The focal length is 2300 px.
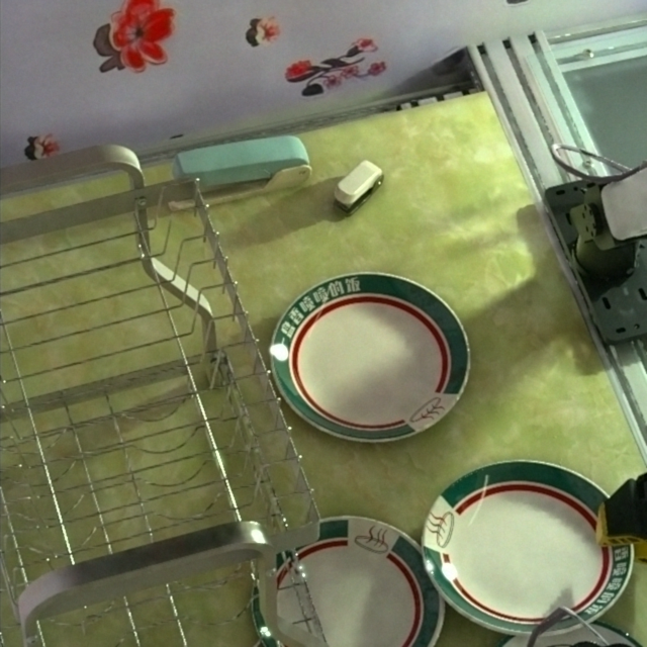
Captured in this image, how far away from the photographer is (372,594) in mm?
2177

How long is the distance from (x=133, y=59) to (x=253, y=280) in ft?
0.88

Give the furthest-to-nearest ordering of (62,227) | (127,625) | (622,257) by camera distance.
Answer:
(622,257) > (127,625) > (62,227)

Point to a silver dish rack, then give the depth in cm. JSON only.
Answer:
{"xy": [176, 550], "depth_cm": 174.5}

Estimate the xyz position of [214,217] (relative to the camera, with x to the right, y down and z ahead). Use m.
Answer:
(-0.114, -0.111, 2.421)

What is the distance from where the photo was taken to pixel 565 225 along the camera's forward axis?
7.890 feet

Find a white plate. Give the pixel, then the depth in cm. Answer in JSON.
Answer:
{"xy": [369, 351], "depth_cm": 232.6}

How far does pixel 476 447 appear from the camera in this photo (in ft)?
7.47

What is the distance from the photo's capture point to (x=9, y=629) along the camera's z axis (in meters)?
2.15

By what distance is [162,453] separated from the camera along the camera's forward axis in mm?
2212

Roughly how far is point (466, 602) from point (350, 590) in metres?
0.11

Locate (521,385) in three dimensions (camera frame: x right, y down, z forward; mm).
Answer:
(199, 63, 2317)

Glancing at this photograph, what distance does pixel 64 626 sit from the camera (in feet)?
7.08

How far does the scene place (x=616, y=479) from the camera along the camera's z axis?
226.0 centimetres

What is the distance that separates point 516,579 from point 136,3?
0.70m

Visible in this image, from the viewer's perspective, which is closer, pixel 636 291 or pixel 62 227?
pixel 62 227

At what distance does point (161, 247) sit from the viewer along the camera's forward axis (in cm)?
239.8

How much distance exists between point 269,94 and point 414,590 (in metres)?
0.63

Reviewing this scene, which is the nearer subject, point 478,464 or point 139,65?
point 478,464
